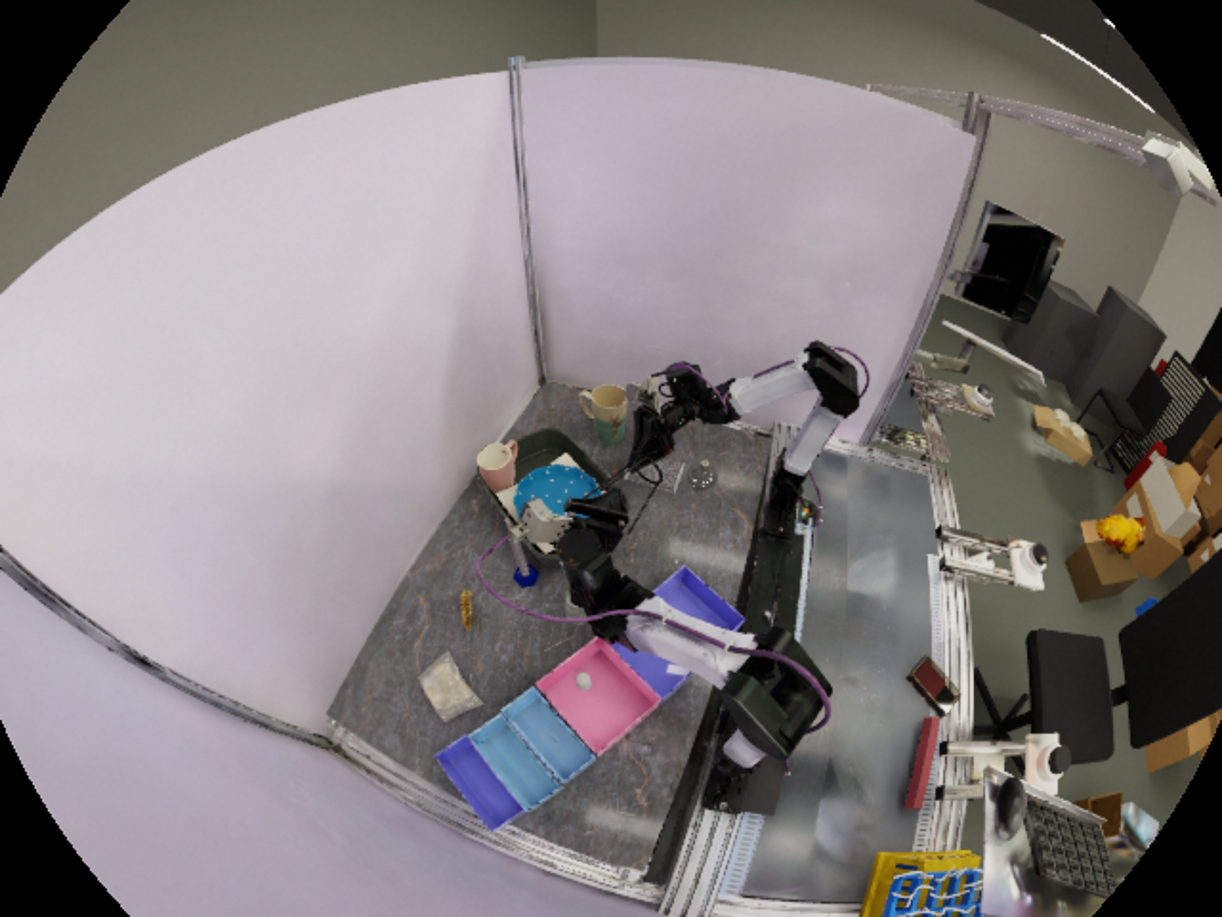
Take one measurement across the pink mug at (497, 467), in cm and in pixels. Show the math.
Real span ≈ 11.7 cm
Edges: (497, 443), (497, 492)
Span in pixels = 492 - 443 = 49 px
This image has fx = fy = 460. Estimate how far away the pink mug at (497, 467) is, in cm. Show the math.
Depth = focal length × real span / span in pixels = 460 × 11.7 / 49 = 109.8 cm
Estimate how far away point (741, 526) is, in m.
1.04
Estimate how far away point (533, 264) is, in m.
1.12
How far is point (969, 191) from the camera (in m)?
0.66
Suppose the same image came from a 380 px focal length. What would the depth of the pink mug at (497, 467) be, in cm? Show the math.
Depth = focal length × real span / span in pixels = 380 × 11.7 / 49 = 90.7 cm
